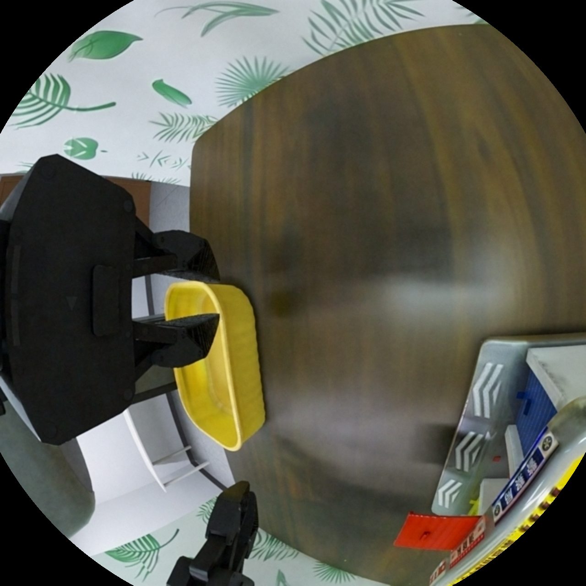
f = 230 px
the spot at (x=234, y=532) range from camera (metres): 0.131
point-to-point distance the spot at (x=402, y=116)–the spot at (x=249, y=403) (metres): 0.368
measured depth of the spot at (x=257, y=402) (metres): 0.285
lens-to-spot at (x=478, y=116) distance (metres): 0.112
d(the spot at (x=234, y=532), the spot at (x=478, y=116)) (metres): 0.450
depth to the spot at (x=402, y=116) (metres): 0.156
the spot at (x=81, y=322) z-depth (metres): 0.046
